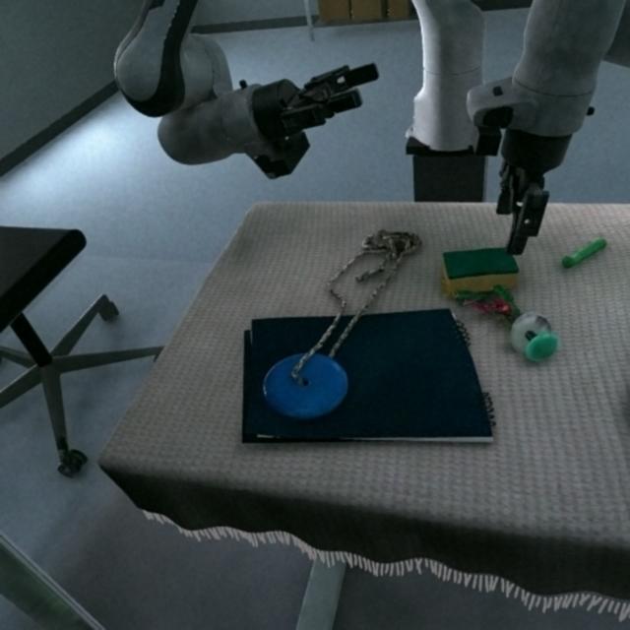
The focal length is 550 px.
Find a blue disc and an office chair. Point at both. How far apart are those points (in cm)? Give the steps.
Blue disc: at (332, 387), depth ~ 65.0 cm
Office chair: at (33, 246), depth ~ 155.2 cm
Offset in the image plane ~ 85.5 cm
Depth offset = 155.2 - 65.0 = 90.2 cm
Total distance = sqrt(offset in the image plane**2 + depth offset**2) = sqrt(85.5**2 + 90.2**2) = 124.3 cm
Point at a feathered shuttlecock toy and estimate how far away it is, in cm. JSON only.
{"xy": [530, 337], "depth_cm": 66.6}
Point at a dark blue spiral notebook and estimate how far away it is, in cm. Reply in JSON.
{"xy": [387, 358], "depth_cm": 69.5}
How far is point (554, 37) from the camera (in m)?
0.551
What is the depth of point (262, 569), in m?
1.291
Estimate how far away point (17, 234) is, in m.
1.619
